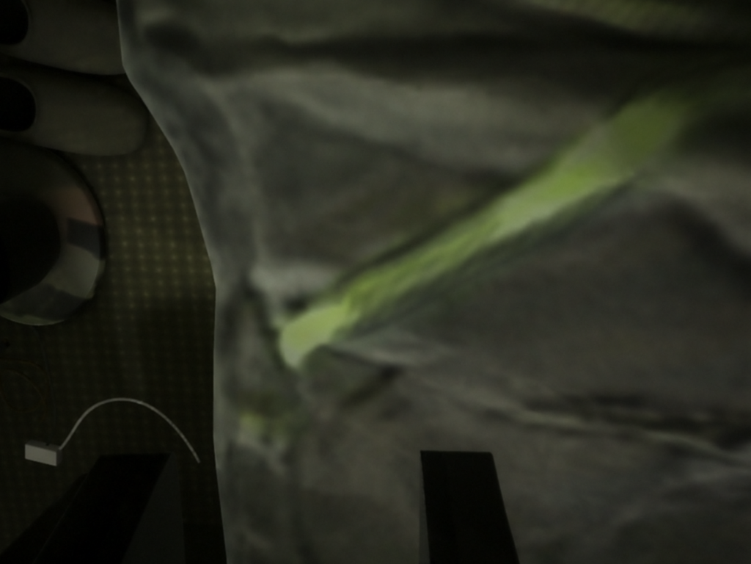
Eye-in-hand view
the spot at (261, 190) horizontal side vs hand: Left
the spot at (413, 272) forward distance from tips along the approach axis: 3 inches
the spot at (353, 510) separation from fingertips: 4 inches
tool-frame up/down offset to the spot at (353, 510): 2 inches down
